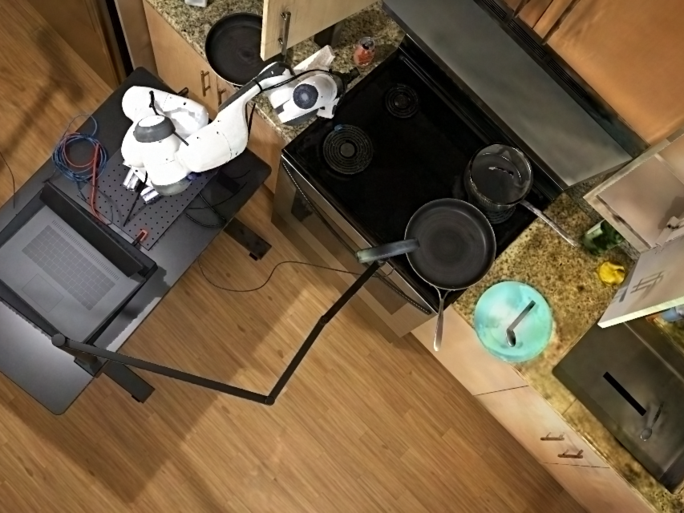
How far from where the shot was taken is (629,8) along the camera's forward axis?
1.589m

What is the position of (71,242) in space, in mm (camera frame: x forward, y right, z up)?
(2597, -859, 45)

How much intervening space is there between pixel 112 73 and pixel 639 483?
8.446 feet

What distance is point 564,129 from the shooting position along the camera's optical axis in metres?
1.939

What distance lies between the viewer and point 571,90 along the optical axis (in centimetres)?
191.3

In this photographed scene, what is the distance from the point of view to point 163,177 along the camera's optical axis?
214.8 cm

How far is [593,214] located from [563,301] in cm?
33.5

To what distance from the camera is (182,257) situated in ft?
9.027

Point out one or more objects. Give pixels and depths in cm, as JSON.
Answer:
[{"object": "frying pan", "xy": [465, 247], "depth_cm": 269.8}, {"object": "pot", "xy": [467, 180], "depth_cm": 270.2}, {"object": "laptop computer", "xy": [65, 288], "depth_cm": 256.5}]

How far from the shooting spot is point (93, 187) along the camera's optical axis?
2.730 meters

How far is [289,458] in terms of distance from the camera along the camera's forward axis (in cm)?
343.8

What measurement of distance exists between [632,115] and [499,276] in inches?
40.66

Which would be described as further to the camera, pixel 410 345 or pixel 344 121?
pixel 410 345

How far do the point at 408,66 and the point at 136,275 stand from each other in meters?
1.174

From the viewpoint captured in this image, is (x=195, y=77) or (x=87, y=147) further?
(x=195, y=77)

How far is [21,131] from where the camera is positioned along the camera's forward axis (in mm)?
3601

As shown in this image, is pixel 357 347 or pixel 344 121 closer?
pixel 344 121

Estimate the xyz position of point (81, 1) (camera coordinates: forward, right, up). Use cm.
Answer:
(289.3, -92.2, 90.5)
